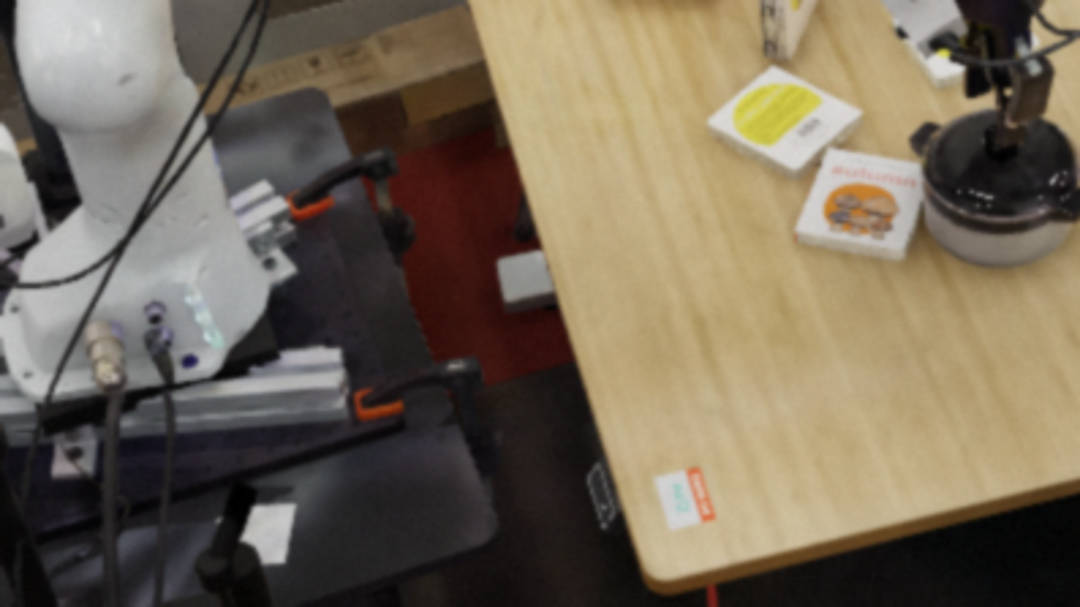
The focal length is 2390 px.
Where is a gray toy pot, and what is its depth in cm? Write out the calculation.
Position in the image: (964, 240)
Edge pixels: (928, 225), (1071, 227)
Size in pixels = sqrt((1071 - 928)^2 + (227 - 225)^2) = 143 px
Real size ≈ 11.3 cm
Distance from the camera = focal length * real size / size in pixels = 2390 * 11.3 / 143 = 188.9 cm
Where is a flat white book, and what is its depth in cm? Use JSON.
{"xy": [763, 121], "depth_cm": 201.1}
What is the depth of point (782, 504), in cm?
173.9
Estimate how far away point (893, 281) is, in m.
1.888
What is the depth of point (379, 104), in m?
3.238
